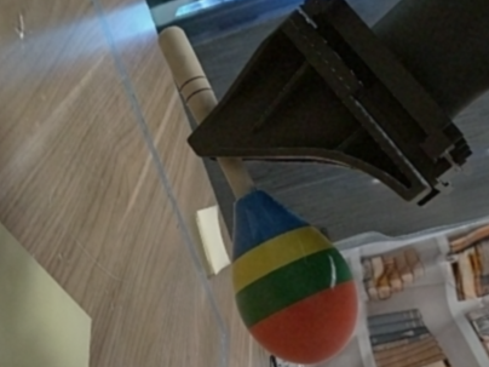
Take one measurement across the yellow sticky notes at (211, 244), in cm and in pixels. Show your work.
Real span ≈ 7.6 cm
Endpoints: (202, 209), (219, 269)
Span in pixels = √((219 − 202)² + (269 − 209)²) = 62 px
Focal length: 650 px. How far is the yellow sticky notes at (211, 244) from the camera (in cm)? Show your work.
Distance = focal length × real span / span in pixels = 650 × 7.6 / 62 = 79.7 cm
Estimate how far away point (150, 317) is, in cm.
52.9
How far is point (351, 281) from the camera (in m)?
0.306
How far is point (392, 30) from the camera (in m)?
0.279
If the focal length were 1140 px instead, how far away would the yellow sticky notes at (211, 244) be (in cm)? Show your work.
Distance = focal length × real span / span in pixels = 1140 × 7.6 / 62 = 139.7 cm
